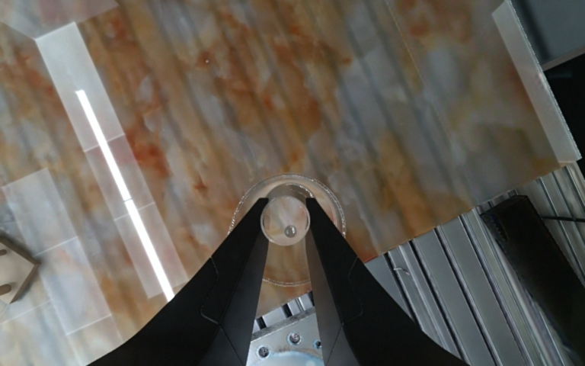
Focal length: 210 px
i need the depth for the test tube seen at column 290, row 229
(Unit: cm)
24
